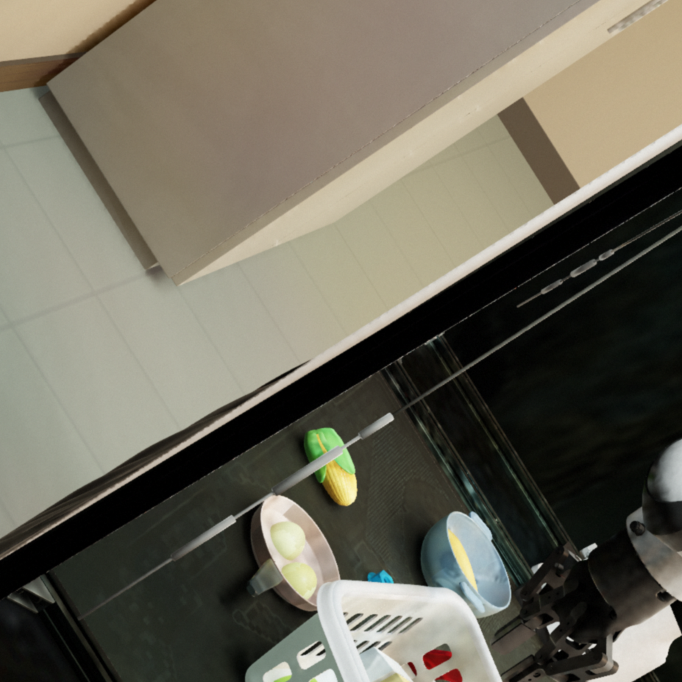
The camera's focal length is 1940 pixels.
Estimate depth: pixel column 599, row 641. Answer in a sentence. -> The picture puts pixel column 599, row 641 at a depth of 1.65 m.
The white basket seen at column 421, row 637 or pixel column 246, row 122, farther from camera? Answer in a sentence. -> From the camera's viewpoint, the farther of the white basket seen at column 421, row 637 and pixel column 246, row 122 is pixel column 246, row 122.
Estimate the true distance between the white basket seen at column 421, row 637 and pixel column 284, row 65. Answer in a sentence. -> The segment joining the white basket seen at column 421, row 637 and pixel column 284, row 65 has a length of 1.82 m.
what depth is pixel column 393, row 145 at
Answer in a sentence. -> The depth of pixel column 393, row 145 is 3.50 m.
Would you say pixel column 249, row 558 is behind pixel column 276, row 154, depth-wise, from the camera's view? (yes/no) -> no
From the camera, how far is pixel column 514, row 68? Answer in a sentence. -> The depth of pixel column 514, row 68 is 3.49 m.
